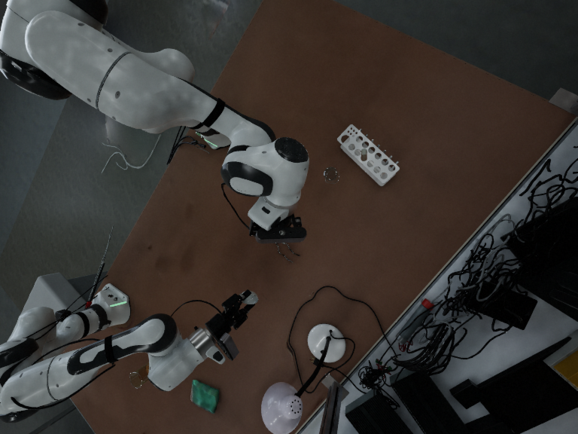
Q1. The small black block near (470, 392) is how far from the camera?
A1. About 773 mm

Q2. Checking: how far is the green folded cloth near (205, 398) from my camera right now?
A2. About 1086 mm

Q3. Could you figure out which of point (284, 25) and the white desk lamp near (281, 409) is farther away?
A3. Point (284, 25)

